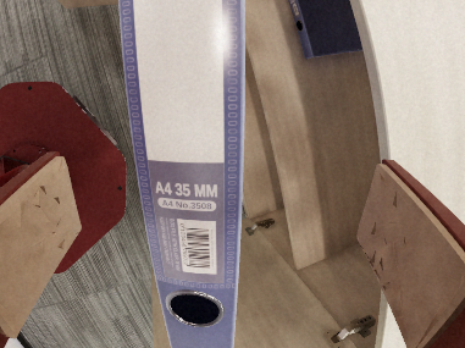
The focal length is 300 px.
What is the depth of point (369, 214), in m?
0.066
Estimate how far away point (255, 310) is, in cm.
70.7
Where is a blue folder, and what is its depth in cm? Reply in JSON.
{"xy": [204, 58], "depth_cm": 7.7}
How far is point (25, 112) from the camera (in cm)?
73.5
